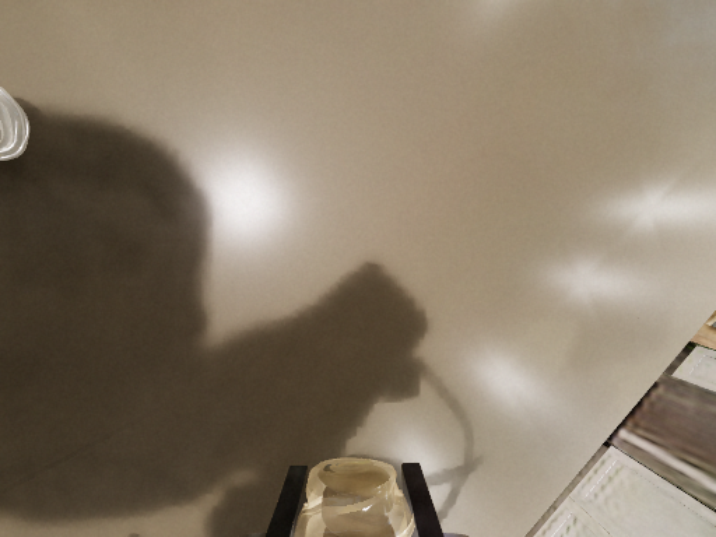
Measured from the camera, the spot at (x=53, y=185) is 135 mm away.
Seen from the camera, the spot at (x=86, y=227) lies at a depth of 141 mm.
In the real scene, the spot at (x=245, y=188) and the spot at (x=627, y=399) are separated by 459 mm, point to point.
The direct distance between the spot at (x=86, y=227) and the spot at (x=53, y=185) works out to 24 mm.
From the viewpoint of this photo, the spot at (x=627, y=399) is 305 mm away.
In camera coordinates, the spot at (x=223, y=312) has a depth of 167 mm.
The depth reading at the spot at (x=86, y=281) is 145 mm.
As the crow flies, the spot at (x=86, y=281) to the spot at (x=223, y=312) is 72 mm.
